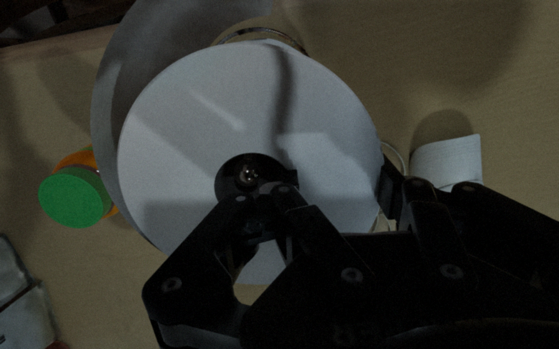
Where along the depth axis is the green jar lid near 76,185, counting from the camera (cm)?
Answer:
31.2 centimeters
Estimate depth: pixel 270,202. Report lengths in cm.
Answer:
12.5 centimeters
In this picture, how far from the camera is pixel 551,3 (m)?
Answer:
0.409 meters
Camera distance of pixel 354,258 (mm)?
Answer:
79 millimeters
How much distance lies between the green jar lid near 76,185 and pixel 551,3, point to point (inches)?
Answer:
26.3 inches
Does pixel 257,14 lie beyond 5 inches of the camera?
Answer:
yes
